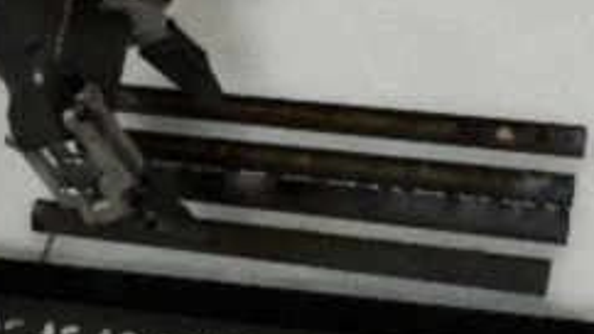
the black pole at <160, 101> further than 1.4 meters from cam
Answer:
No.
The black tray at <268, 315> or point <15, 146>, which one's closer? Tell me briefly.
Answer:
Point <15, 146> is closer to the camera.
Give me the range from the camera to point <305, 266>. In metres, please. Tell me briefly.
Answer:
Somewhere near 0.678 meters.
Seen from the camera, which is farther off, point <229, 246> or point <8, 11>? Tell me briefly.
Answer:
Point <229, 246> is deeper.
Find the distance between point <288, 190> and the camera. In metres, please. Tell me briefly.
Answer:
Around 0.694 meters.
